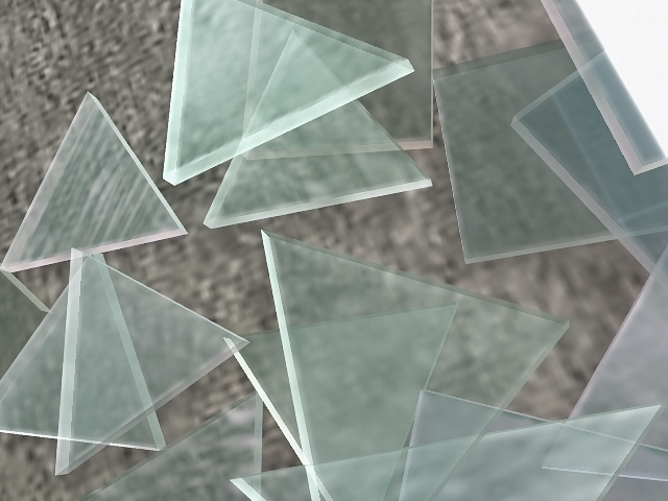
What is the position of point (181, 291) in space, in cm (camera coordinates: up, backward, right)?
(-1.1, -15.7, -4.1)

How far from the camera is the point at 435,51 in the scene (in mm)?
155

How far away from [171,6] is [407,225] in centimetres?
10.5

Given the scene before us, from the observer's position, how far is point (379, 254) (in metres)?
0.145

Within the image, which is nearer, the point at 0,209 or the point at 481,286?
the point at 481,286

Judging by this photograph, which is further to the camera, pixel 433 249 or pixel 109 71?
pixel 109 71

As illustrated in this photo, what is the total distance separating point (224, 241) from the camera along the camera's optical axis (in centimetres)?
15.8

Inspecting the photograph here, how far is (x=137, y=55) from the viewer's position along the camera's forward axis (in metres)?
0.182

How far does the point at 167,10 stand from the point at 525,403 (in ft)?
0.501

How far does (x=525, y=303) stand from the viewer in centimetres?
13.3

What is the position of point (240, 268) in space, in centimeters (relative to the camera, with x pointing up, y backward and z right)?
(-0.5, -15.4, -2.4)

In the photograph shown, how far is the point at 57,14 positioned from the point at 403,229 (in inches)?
5.52

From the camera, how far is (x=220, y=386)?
0.148 meters

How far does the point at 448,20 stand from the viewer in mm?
156

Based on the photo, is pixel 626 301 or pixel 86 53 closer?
pixel 626 301

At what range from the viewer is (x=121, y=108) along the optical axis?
178 millimetres

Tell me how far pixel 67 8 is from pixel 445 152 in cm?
13.7
